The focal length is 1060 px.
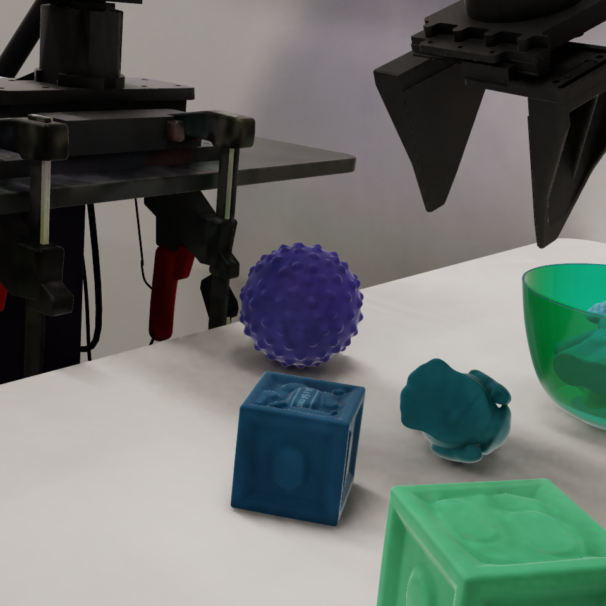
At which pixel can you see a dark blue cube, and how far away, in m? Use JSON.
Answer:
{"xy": [311, 455], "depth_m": 0.507}

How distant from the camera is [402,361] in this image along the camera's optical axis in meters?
0.76

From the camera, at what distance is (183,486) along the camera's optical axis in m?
0.54

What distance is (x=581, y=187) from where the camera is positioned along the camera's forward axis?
510 millimetres

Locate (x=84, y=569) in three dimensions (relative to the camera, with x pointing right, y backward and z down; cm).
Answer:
(-9.4, -45.5, 11.5)

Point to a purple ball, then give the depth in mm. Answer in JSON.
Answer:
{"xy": [290, 304], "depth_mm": 683}

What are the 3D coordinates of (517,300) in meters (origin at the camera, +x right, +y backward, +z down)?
(0.193, -0.952, -0.002)

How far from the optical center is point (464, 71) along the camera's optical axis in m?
0.50

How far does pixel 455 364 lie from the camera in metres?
0.77

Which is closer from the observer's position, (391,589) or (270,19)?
(391,589)

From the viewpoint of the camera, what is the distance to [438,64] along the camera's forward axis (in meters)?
0.55

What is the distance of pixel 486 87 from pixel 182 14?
46.98 inches

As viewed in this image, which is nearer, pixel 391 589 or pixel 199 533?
pixel 391 589

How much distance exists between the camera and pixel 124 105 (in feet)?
2.75

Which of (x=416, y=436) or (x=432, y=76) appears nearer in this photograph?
(x=432, y=76)

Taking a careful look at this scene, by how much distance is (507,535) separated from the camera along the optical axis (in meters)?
0.29

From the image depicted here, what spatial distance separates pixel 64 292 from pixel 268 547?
27.1cm

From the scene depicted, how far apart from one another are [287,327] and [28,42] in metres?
0.74

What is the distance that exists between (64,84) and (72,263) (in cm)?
13.9
